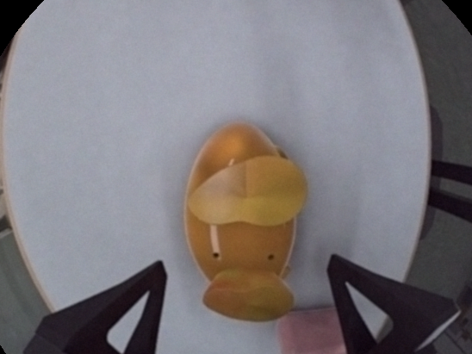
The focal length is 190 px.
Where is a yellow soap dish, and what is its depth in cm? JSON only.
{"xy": [245, 185], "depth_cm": 7.6}
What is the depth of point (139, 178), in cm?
12.7
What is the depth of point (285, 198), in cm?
7.8
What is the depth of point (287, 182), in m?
0.08
